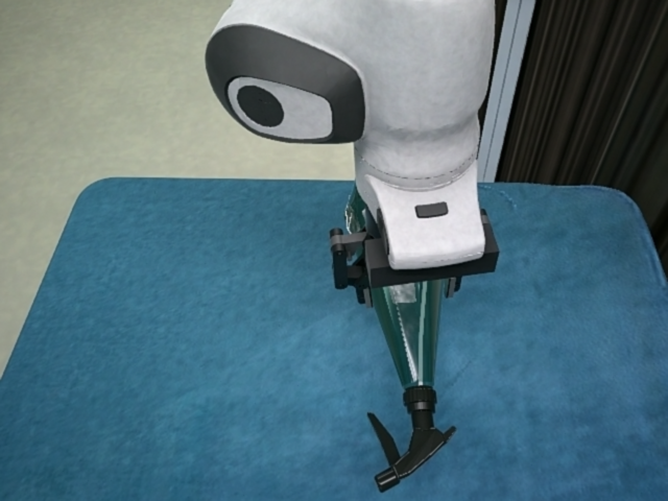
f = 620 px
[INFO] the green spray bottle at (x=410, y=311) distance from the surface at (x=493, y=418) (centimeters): 17.4
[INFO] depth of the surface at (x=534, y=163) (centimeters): 107.9
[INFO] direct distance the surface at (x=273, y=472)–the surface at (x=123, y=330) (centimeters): 25.0
